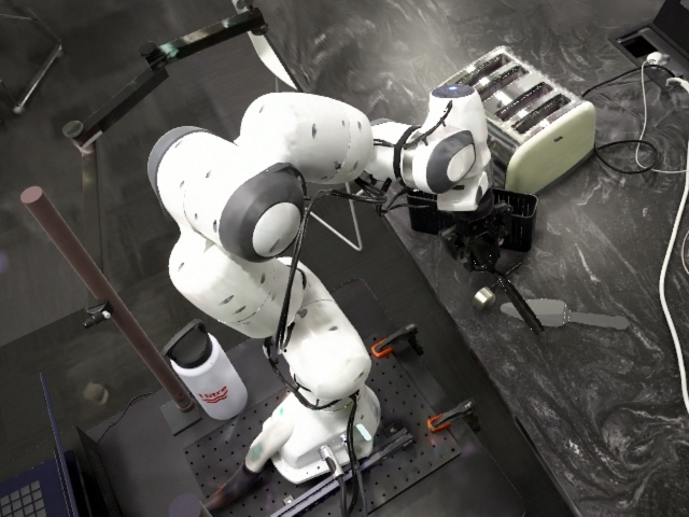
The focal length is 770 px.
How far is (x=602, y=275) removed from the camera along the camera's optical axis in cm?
148.3

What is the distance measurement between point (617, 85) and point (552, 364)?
29.54 inches

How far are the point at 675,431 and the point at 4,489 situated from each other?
3.899 feet

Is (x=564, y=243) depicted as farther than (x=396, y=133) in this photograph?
Yes

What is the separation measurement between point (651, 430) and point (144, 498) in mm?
936

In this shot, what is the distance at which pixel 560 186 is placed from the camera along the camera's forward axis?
162.4 cm

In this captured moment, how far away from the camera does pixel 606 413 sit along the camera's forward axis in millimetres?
1323

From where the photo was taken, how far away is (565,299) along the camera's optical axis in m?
1.465

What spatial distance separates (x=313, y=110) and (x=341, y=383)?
15.45 inches

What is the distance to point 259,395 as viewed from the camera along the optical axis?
5.093 feet

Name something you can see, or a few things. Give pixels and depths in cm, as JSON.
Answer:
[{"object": "black spoon", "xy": [478, 252], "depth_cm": 140.3}, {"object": "white drinking bottle", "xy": [201, 348], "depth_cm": 135.5}, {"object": "cake server", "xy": [556, 316], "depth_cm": 143.7}]

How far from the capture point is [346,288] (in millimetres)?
1666

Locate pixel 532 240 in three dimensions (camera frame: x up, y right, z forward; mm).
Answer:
(36, 380, 1538)

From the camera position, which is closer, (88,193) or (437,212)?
(88,193)

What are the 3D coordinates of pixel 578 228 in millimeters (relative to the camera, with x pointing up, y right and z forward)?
(61, 480, 1554)

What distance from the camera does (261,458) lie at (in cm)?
135.3

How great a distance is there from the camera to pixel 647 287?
1452 mm

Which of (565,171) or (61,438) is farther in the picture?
(565,171)
